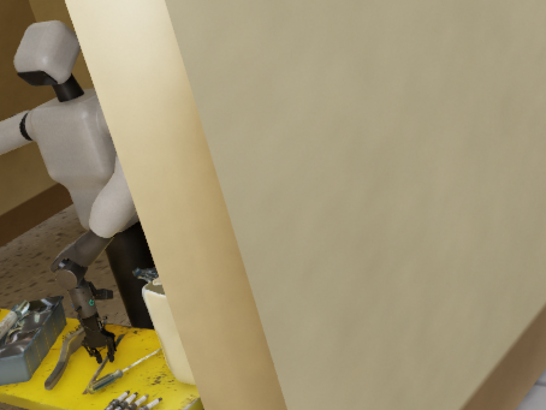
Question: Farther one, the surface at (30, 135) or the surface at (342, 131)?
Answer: the surface at (30, 135)

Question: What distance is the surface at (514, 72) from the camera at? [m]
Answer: 2.66 m

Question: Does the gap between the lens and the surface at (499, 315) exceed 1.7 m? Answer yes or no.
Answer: yes

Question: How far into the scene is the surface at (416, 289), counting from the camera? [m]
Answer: 2.27 m

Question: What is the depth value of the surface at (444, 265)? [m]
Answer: 2.38 m

